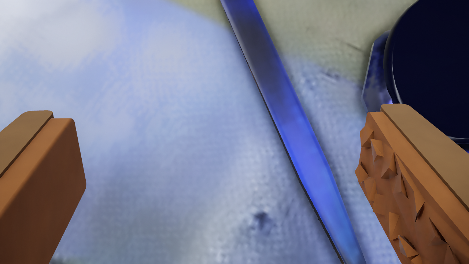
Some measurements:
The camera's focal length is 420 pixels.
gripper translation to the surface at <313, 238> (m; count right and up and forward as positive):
[0.03, -0.05, 0.04]
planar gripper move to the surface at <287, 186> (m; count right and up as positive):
[0.02, -0.04]
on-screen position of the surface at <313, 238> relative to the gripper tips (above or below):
below
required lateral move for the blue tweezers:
right
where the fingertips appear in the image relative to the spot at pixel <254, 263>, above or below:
above
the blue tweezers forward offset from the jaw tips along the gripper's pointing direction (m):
0.06
